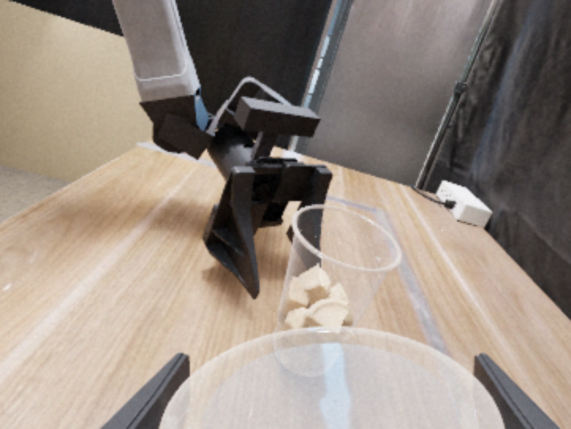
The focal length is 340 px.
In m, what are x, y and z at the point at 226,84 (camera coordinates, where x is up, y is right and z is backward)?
(0.736, -0.302, -1.864)

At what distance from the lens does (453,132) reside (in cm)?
89.9

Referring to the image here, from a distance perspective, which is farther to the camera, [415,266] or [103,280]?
[415,266]

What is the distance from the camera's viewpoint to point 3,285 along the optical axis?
1.081 ft

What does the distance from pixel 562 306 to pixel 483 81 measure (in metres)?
0.590

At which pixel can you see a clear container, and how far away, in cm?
[361,252], 32.6 cm

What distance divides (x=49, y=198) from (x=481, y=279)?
0.607 meters

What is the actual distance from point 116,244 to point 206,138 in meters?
0.145

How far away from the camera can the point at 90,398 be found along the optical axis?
10.62 inches

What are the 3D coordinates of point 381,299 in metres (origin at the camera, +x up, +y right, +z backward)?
(-0.100, 0.124, -0.429)

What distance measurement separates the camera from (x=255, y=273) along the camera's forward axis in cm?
34.3

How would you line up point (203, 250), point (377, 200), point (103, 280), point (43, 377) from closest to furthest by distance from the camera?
point (43, 377)
point (103, 280)
point (203, 250)
point (377, 200)

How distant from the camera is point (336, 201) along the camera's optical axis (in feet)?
2.138

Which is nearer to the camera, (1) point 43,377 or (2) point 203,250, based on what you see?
(1) point 43,377

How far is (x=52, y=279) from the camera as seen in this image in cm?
34.6

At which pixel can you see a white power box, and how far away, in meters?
(475,211), 0.717 meters

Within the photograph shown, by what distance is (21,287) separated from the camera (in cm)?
33.2

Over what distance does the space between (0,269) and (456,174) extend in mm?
926

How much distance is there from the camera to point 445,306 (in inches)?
17.65
